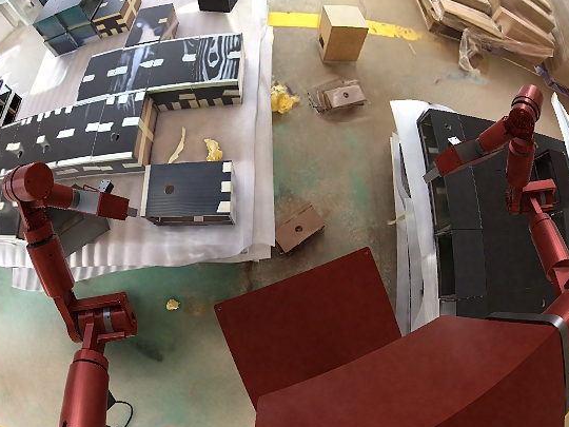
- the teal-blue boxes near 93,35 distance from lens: 87.7 cm.
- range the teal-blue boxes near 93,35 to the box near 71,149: 62.0 cm.
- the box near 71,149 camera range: 67.5 cm.
